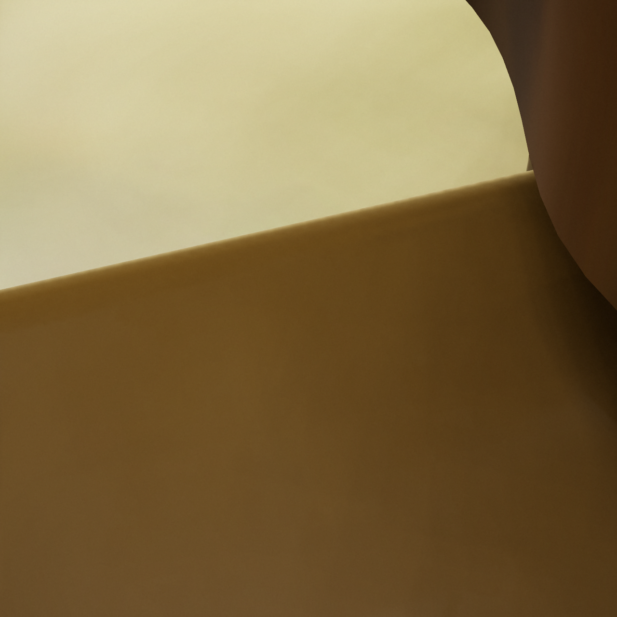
Does the spot at x=159, y=174 fall at a range of less than 200 cm from the camera? Return JSON.
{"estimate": true}
Guess how far the spot at x=55, y=145 is from the lens. (in cm) Return JSON.
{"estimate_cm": 101.5}
What's the distance to the spot at x=228, y=290 from the camera position (cm)? Return JSON.
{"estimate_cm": 24.5}
Camera-to-spot at x=461, y=421 range (cm)? Return JSON.
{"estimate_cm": 22.1}
Can you measure the spot at x=55, y=145 to the spot at x=461, y=421 (cm)? Return JSON.
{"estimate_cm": 86.9}
Let me check the distance from the spot at x=373, y=513 to the spot at x=184, y=368. (in cm) Return JSON.
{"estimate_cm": 5.7}
what is distance of the spot at x=184, y=368 to the camera
(in cm) Return JSON.
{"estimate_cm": 23.1}
